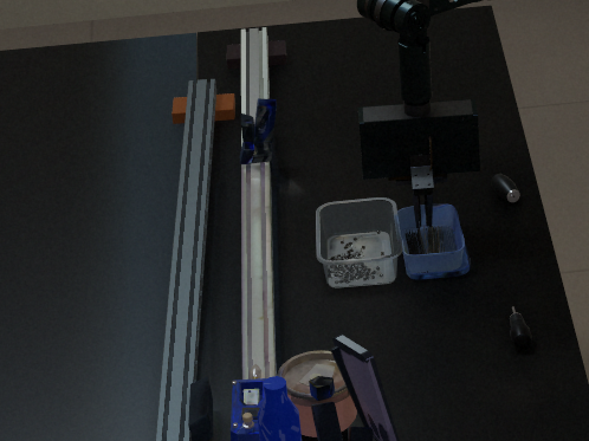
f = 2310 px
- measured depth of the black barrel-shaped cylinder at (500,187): 3.08 meters
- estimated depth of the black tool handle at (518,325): 2.79 meters
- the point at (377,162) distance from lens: 2.95 meters
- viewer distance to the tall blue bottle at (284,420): 2.40 meters
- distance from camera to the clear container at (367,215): 3.04 meters
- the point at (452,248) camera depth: 2.99 meters
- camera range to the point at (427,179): 2.94 meters
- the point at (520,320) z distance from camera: 2.81 meters
